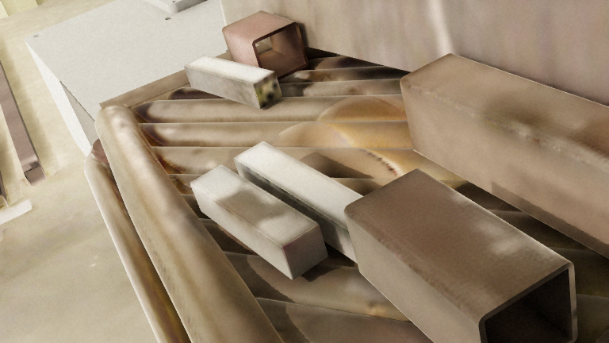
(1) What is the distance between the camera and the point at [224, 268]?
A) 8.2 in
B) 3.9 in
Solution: A) 8.2 in
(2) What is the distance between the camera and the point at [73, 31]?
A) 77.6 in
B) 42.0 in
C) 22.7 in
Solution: B) 42.0 in
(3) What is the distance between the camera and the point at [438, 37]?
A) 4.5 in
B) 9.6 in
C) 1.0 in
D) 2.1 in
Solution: B) 9.6 in
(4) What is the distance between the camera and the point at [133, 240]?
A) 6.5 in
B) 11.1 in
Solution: B) 11.1 in
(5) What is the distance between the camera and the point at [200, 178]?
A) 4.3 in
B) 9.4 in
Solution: B) 9.4 in
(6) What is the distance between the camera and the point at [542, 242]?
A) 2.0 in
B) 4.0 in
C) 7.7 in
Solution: C) 7.7 in
